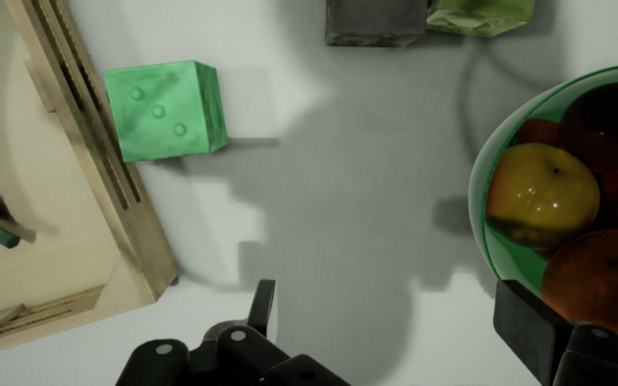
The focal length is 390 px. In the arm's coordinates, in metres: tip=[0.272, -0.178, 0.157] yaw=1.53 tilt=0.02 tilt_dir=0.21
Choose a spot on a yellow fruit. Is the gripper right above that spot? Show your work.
Yellow fruit: pixel (562, 206)
Going straight down, the gripper lands at: (346, 205)
Offset right in the image ≈ 0.098 m
Offset up in the image ≈ 0.025 m
Image right, in the arm's axes = (cos(yaw), sin(yaw)) = (cos(1.53), sin(1.53)) = (0.041, 0.999)
Image up, in the arm's axes = (-sin(yaw), cos(yaw)) = (-0.999, 0.041)
Move = offset right * image right + offset up * image up = 0.098 * (0.041, 0.999) + 0.025 * (-0.999, 0.041) = (-0.021, 0.099) m
New position = tip + move = (0.272, -0.178) + (-0.021, 0.099) = (0.251, -0.079) m
Length of the move = sqrt((-0.021)^2 + 0.099^2) = 0.101 m
Lined up (within 0.02 m)? 0.101 >= 0.02, so no
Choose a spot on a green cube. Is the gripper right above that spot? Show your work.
Green cube: pixel (147, 101)
Going straight down, the gripper lands at: (346, 205)
Offset right in the image ≈ -0.124 m
Offset up in the image ≈ 0.077 m
Image right, in the arm's axes = (cos(yaw), sin(yaw)) = (cos(1.53), sin(1.53)) = (0.041, 0.999)
Image up, in the arm's axes = (-sin(yaw), cos(yaw)) = (-0.999, 0.041)
Move = offset right * image right + offset up * image up = -0.124 * (0.041, 0.999) + 0.077 * (-0.999, 0.041) = (-0.082, -0.121) m
New position = tip + move = (0.272, -0.178) + (-0.082, -0.121) = (0.190, -0.299) m
Length of the move = sqrt((-0.082)^2 + (-0.121)^2) = 0.146 m
Lined up (within 0.02 m)? 0.146 >= 0.02, so no
